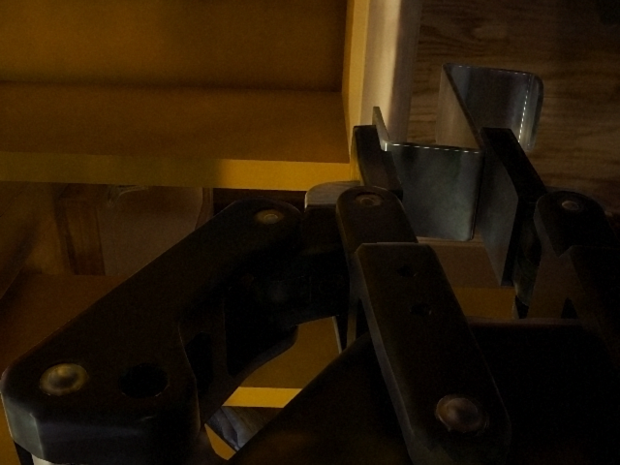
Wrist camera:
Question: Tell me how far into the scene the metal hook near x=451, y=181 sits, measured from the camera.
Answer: 0.154 m

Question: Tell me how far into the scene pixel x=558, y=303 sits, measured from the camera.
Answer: 0.107 m

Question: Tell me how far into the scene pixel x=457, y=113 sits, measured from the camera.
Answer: 0.179 m

